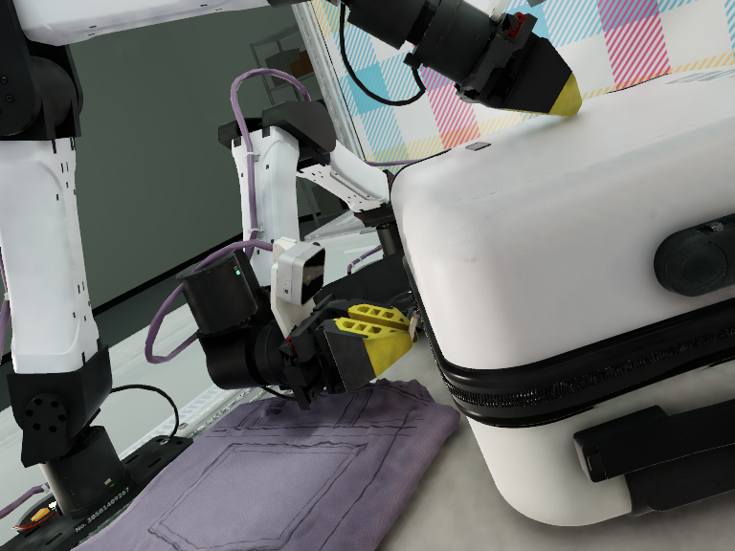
**Next: the point at (257, 473) or the point at (537, 420), which is closer to the camera? Answer in a sentence.**
When the point at (257, 473) and the point at (537, 420) are compared by distance to the camera, the closer is the point at (537, 420).

**Estimate, in the real 3D scene, the distance from the point at (197, 489) to the point at (683, 14). Round it. Answer in a sentence.**
The segment joining the point at (197, 489) and the point at (683, 14) has a length of 98 centimeters.

**Depth of the point at (197, 489) from the viewer? Round it. Answer in a sentence.**
The depth of the point at (197, 489) is 52 centimeters.

**The point at (77, 445) closer than the point at (605, 204)?**
Nope.

**how far away is the point at (271, 178) from the camera in this shot
Round it. Answer in a sentence.**
The distance from the camera to the point at (271, 178) comes out to 67 centimeters.

**If I'm looking through this camera, how far away is the point at (683, 14)? Round it. Answer in a sentence.**
The depth of the point at (683, 14) is 97 centimeters.

**Length of the straight line joining the point at (537, 420) and the point at (271, 178)? Round it. Answer in a sentence.**
The point at (271, 178) lies at a distance from the point at (537, 420) of about 43 centimeters.

**Roughly how far is the point at (605, 204) from the point at (77, 445) in the actual scene? Round it. Answer in a sentence.**
The direct distance between the point at (605, 204) and the point at (77, 445) works out to 50 centimeters.

